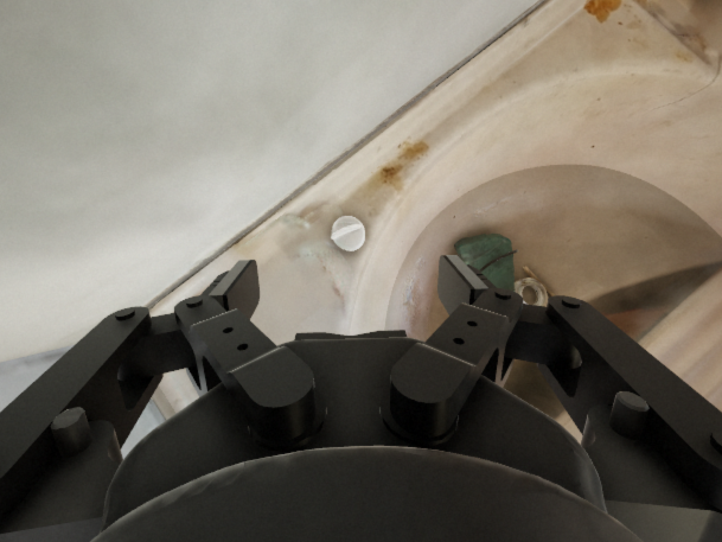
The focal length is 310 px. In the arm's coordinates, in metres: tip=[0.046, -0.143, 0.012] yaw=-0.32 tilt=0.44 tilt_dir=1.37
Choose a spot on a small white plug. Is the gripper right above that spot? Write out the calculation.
Small white plug: pixel (349, 240)
Where the gripper would land: (354, 274)
Gap right in the picture ≈ -0.002 m
Gap up in the picture ≈ 0.024 m
Picture right, in the arm's axes = (cos(yaw), sin(yaw)) = (cos(-0.32), sin(-0.32)) = (0.949, -0.315)
Picture up, in the arm's axes = (-sin(yaw), cos(yaw)) = (0.315, 0.949)
Move = gap right × picture right + gap up × picture up = -0.002 × (0.949, -0.315) + 0.024 × (0.315, 0.949) = (0.006, 0.023) m
Goal = tip + move = (0.046, -0.143) + (0.006, 0.023) = (0.052, -0.120) m
Length of the move = √(0.006² + 0.023²) = 0.024 m
Lined up (within 0.02 m)? 0.024 ≥ 0.02, so no
